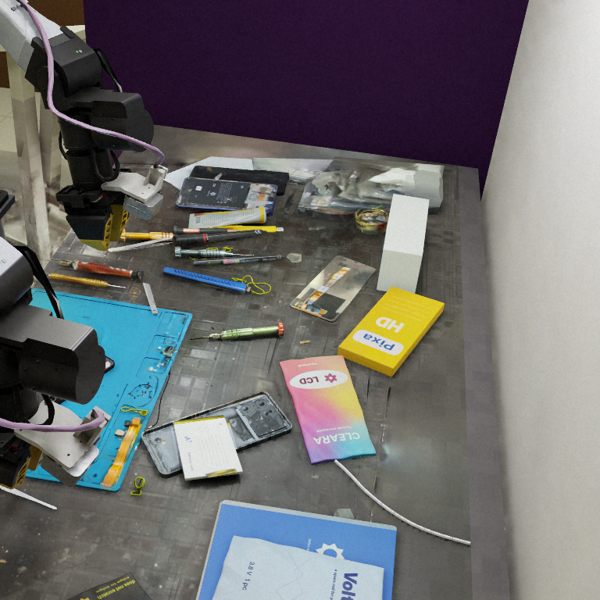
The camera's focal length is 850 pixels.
[INFO] est. distance the white phone battery at (200,459) to the loose phone screen at (332,290): 0.40m
[INFO] the loose phone screen at (332,290) distance from lens: 1.29m
[INFO] the white phone battery at (200,459) real width: 0.06m
[INFO] the white phone battery at (200,459) z distance from camera: 0.99m
